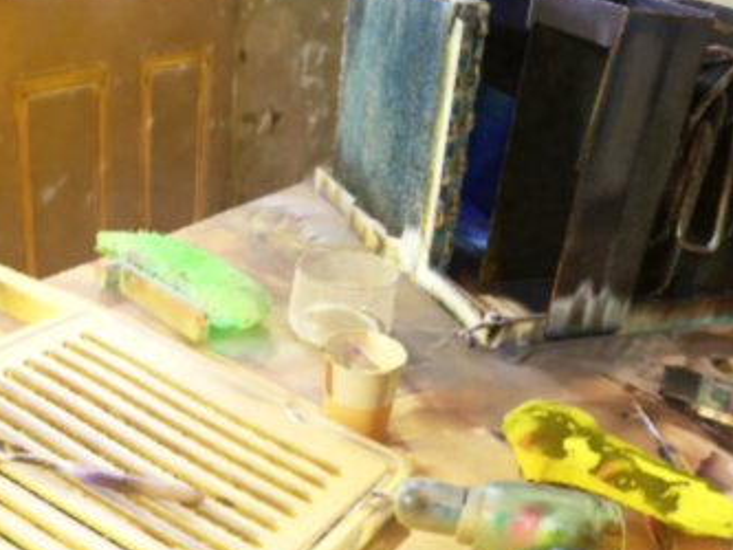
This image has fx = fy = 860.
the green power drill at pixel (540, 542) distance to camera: 23 inches.
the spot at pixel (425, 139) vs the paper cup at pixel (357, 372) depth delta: 13 inches.
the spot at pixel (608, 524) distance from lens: 24 inches.
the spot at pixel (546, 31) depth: 39 inches.
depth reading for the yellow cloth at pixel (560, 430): 28 inches.
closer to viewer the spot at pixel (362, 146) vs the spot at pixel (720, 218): The spot at pixel (720, 218).
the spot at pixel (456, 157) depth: 41 inches.
